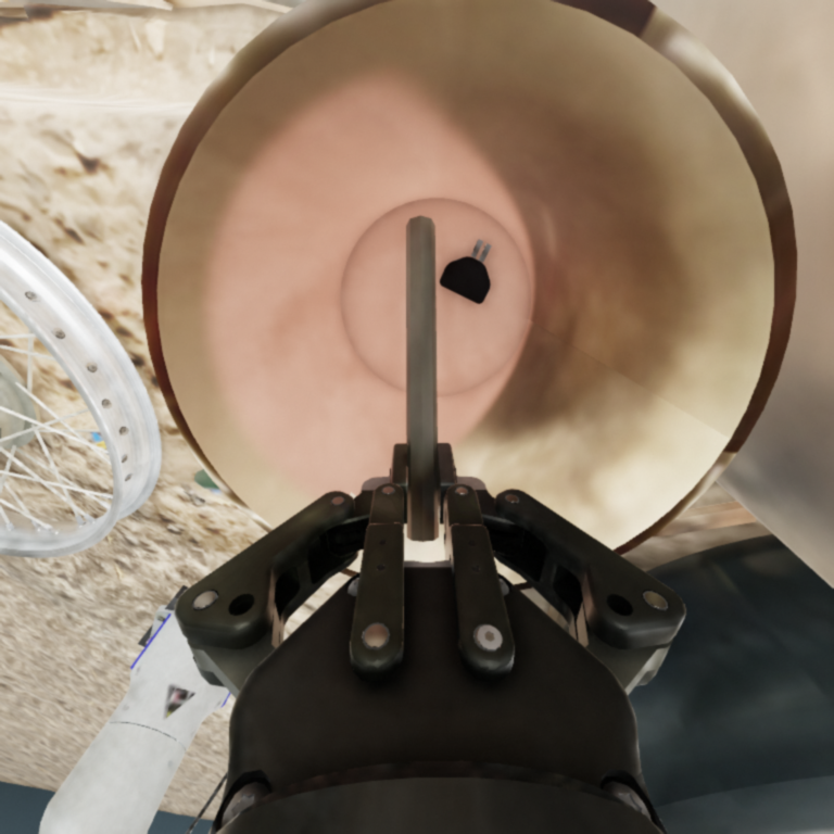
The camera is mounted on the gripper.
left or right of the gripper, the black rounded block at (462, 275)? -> right
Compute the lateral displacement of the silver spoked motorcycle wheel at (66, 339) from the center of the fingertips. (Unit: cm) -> left: 32.3 centimetres
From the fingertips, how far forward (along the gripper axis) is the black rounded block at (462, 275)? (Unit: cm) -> about 13.7 centimetres
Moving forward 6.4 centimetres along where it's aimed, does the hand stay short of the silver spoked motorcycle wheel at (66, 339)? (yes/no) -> yes
